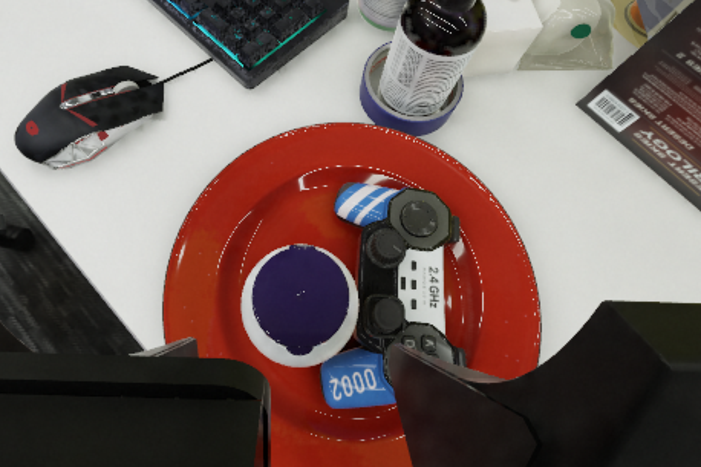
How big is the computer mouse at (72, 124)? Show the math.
True size ≈ 11.8 cm
Opposite edges: (25, 157), (146, 73)
Apparent size = √((146 - 25)² + (157 - 73)²) = 147 px
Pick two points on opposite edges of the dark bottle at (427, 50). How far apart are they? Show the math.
True size ≈ 5.5 cm
Opposite edges: (393, 39), (467, 64)
Apparent size = √((467 - 393)² + (64 - 39)²) = 78 px
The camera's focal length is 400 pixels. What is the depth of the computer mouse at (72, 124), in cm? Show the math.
Depth = focal length × true size / apparent size = 400 × 11.8 / 147 = 32.1 cm
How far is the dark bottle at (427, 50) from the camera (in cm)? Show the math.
Depth = focal length × true size / apparent size = 400 × 5.5 / 78 = 28.2 cm
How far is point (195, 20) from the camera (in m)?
0.373
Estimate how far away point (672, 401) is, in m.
0.047
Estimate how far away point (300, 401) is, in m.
0.269
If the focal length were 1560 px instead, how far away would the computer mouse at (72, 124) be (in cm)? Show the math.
Depth = focal length × true size / apparent size = 1560 × 11.8 / 147 = 125.2 cm
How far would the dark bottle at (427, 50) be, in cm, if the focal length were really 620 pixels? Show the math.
Depth = focal length × true size / apparent size = 620 × 5.5 / 78 = 43.7 cm
